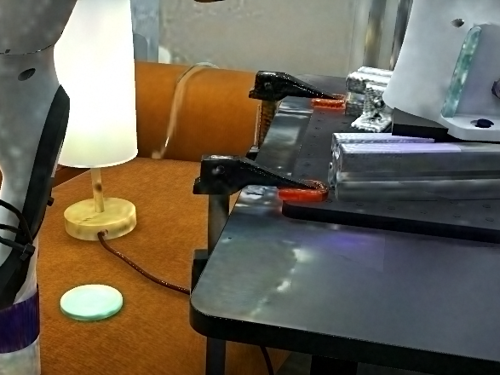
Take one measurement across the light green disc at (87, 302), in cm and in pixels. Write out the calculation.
True size ≈ 8.4 cm
Edges: (60, 302), (122, 302)
Size in pixels = 122 - 60 = 62 px
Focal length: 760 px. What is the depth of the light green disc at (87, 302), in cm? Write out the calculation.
Depth = focal length × true size / size in pixels = 760 × 8.4 / 62 = 103.0 cm
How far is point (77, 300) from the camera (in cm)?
103.5
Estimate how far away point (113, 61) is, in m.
1.097
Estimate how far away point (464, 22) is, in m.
0.606
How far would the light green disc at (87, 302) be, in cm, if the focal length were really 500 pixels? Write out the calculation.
Depth = focal length × true size / size in pixels = 500 × 8.4 / 62 = 67.7 cm
